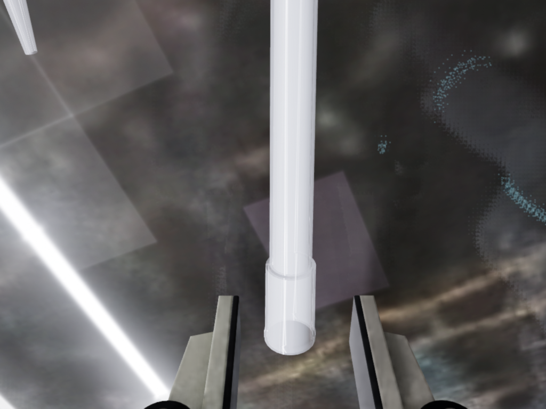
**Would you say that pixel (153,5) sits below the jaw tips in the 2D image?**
no

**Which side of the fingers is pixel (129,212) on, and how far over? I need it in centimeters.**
4 cm to the left

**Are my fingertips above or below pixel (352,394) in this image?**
above

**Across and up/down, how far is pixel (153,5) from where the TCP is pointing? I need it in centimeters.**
3 cm to the left, then 8 cm up

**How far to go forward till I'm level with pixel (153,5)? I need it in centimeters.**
1 cm

